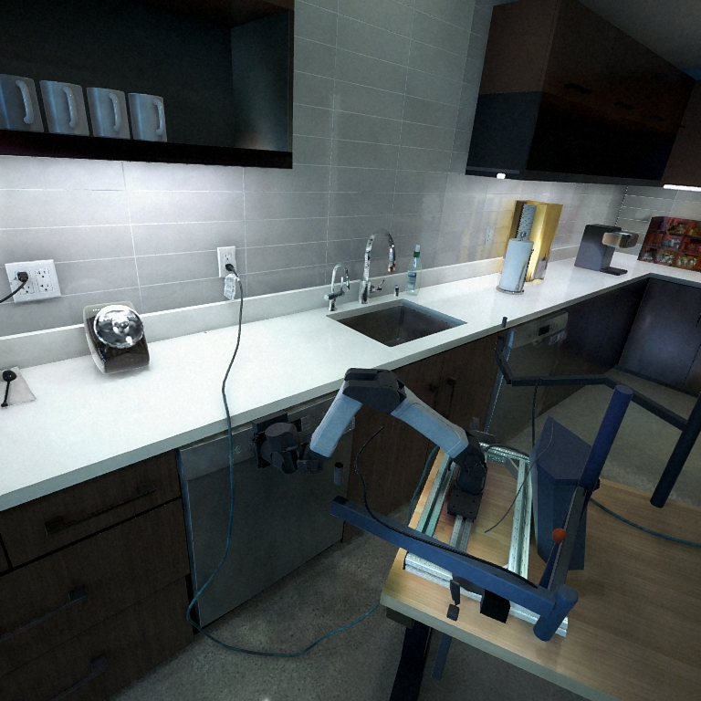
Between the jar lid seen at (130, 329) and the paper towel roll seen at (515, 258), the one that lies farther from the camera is the paper towel roll.
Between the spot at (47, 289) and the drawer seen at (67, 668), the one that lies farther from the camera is the spot at (47, 289).
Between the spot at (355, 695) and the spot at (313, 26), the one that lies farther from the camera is the spot at (313, 26).
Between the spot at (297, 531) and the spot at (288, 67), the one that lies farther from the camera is the spot at (297, 531).
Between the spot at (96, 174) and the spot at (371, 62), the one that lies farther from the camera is the spot at (371, 62).
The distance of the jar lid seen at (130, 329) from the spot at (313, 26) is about 1.24 meters.
